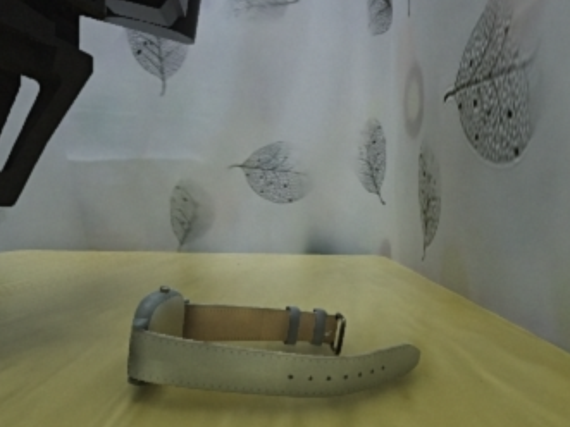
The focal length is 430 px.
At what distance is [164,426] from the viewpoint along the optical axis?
117 mm

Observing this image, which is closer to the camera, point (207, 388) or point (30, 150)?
point (207, 388)

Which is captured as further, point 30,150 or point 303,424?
point 30,150

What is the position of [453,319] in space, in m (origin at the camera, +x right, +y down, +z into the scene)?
(0.101, 0.066, 0.255)

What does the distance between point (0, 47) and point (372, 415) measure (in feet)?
0.650

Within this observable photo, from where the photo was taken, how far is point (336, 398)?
139mm

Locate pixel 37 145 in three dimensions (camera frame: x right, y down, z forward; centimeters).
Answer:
(-11.3, -2.9, 19.3)

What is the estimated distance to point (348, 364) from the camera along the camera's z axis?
136mm

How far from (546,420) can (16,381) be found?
17.9 centimetres

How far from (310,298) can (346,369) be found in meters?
0.177

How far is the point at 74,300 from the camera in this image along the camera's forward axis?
292 millimetres

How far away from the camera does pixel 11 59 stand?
179mm

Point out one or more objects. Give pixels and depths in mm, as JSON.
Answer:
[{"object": "grey watch", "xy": [186, 334], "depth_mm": 168}]

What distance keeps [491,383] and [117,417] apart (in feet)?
0.433

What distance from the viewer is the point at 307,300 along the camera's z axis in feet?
1.002

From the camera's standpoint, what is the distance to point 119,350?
0.184m

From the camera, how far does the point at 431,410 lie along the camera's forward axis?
132 millimetres
